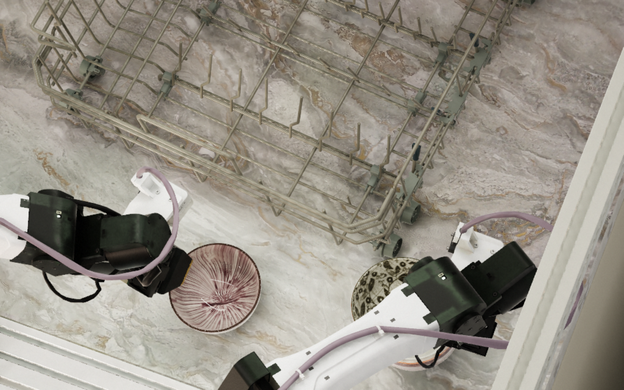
**depth of the metal wire dish rack seen at [411, 213]**
2.67 m

**Find the distance between the surface at [355, 44] and the striped bowl seen at [228, 298].**
0.37 m

**How far does the camera sit from the surface at [355, 44]?**
2.80 m

